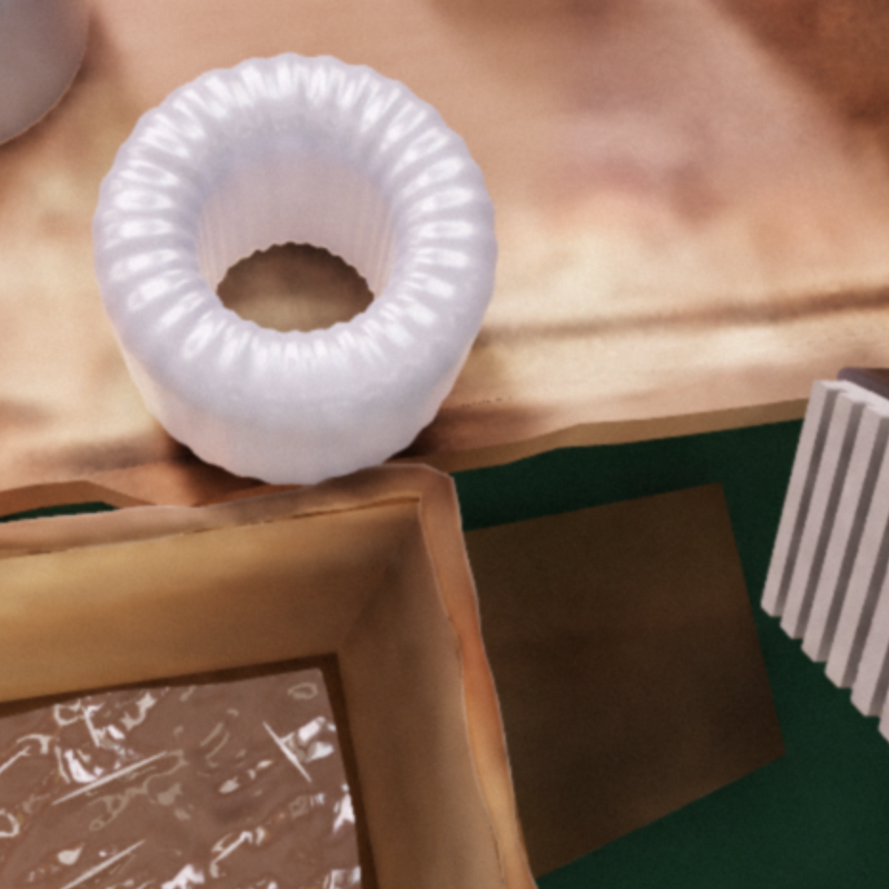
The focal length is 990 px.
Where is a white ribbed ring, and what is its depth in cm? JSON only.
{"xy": [317, 124], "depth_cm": 15.8}
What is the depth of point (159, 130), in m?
0.156
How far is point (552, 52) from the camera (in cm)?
21.0
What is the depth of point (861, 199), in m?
0.206
